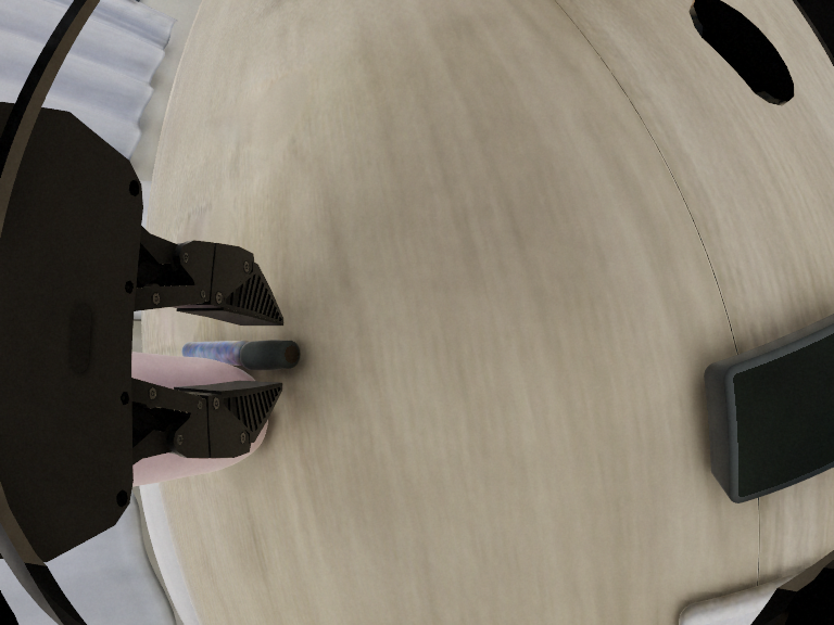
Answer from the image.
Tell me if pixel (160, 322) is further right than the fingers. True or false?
False
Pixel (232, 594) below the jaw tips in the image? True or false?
True.
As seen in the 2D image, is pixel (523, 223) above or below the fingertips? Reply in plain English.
In the 2D image, pixel (523, 223) is above the fingertips.
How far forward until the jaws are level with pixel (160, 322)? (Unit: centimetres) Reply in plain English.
The axial distance from the jaws to pixel (160, 322) is 13.3 centimetres.
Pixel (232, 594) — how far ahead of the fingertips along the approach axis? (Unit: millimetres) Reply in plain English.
Measured along the approach axis, the fingertips are short of pixel (232, 594) by 71 millimetres.
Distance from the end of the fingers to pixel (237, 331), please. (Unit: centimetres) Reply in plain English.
Pixel (237, 331) lies roughly 6.7 centimetres from the fingertips.
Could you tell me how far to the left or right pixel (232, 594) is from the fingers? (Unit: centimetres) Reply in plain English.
The TCP must translate sideways to align with pixel (232, 594), by 7.8 centimetres left.
